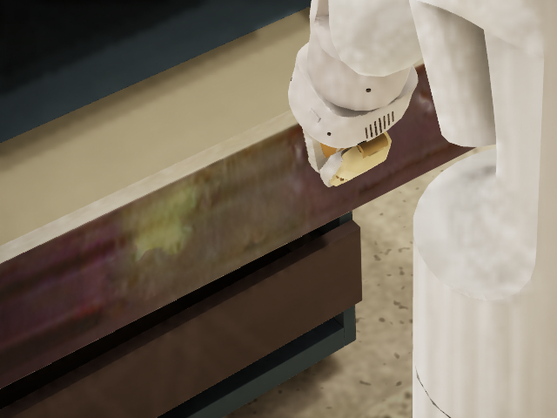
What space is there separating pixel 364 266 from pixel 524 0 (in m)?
1.53

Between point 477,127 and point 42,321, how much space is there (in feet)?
1.83

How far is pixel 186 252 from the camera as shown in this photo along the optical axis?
125.8 centimetres

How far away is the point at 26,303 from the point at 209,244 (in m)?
0.17

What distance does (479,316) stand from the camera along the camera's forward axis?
75.7 cm

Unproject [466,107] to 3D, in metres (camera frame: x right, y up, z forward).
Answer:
(0.098, 0.053, 0.753)

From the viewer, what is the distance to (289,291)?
1794 millimetres

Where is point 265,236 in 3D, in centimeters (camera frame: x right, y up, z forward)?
(-1.2, -2.5, 130.5)

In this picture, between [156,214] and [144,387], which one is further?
[144,387]

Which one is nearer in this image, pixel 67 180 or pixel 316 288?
pixel 67 180

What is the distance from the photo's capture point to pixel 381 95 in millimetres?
1091

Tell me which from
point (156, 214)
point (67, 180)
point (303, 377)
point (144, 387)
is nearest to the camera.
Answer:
point (156, 214)

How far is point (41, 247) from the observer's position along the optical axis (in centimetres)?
115.6

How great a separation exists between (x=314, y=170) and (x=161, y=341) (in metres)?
0.49

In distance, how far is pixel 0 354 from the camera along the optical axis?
3.945ft

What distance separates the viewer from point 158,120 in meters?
1.43

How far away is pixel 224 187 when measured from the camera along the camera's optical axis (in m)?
1.24

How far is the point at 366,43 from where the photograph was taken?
99.1 centimetres

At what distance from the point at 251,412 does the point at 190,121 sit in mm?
652

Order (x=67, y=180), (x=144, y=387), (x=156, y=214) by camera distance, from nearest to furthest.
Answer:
(x=156, y=214) → (x=67, y=180) → (x=144, y=387)

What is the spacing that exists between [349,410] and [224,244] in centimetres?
73.5

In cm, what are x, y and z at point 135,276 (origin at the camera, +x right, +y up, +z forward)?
(-12.2, -5.8, 123.9)

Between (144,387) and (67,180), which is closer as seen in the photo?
(67,180)
